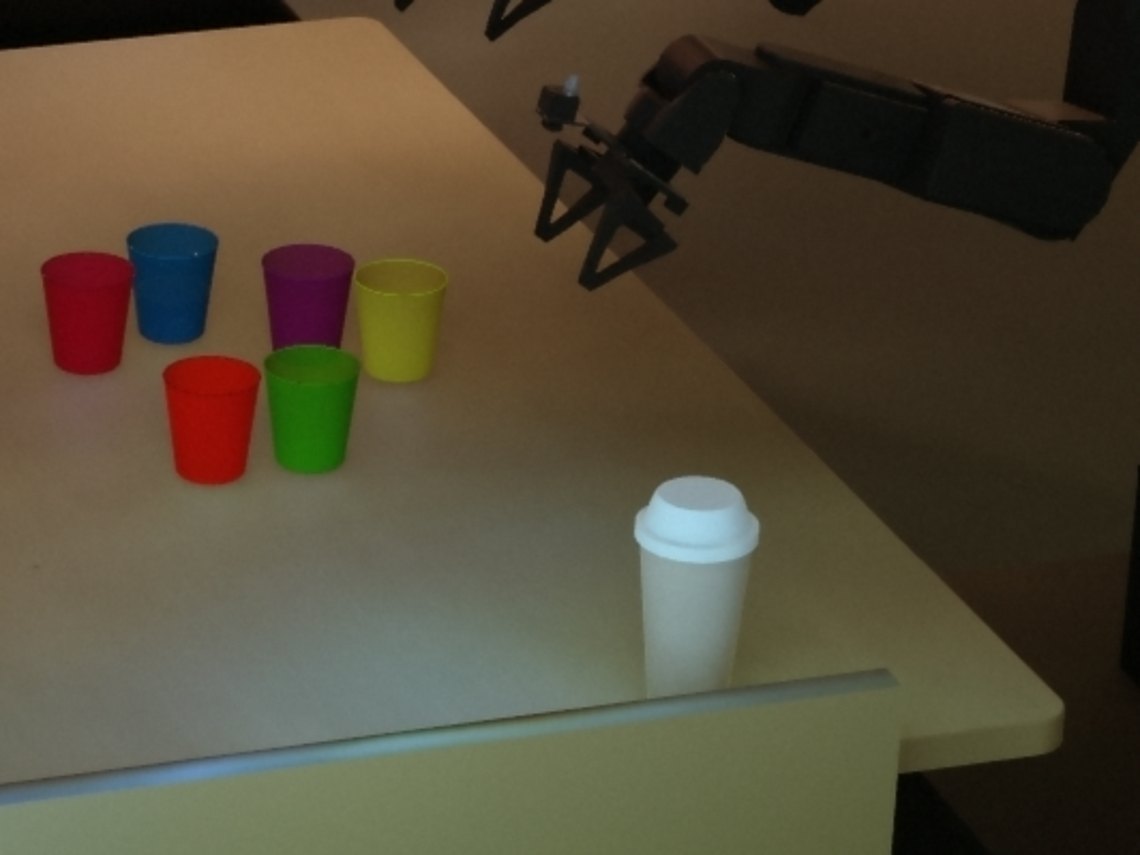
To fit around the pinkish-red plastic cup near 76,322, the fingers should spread 7 centimeters.
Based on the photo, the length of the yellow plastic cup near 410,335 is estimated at 11 centimeters.
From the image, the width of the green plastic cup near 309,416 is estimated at 7 centimeters.
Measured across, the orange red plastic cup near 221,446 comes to 6 centimeters.
